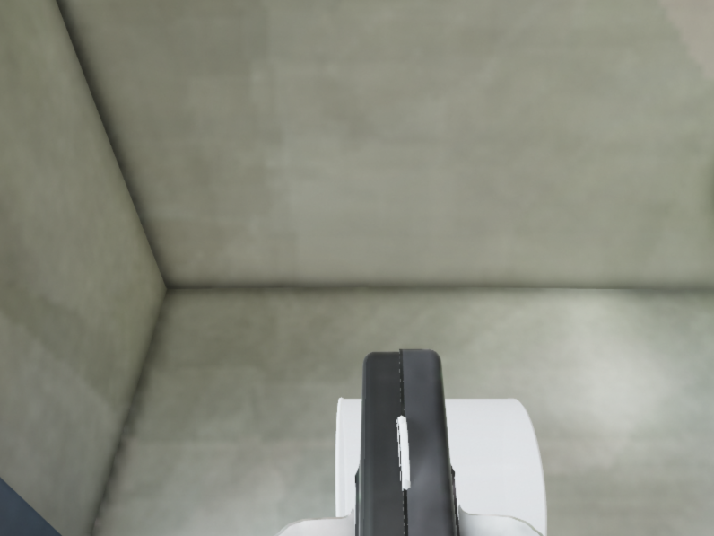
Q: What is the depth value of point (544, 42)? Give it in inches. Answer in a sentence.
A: From the lens, point (544, 42) is about 6.7 in away.
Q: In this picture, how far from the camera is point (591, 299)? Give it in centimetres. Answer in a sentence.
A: Measured from the camera, point (591, 299) is 23.7 cm away.
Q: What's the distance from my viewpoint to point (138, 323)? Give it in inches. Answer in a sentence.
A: Point (138, 323) is at a depth of 8.4 in.
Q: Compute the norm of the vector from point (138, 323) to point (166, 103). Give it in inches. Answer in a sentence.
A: Point (138, 323) and point (166, 103) are 3.0 in apart.
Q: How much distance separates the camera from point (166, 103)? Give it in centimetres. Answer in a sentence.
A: Point (166, 103) has a depth from the camera of 18.6 cm.
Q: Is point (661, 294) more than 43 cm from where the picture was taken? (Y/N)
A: N.
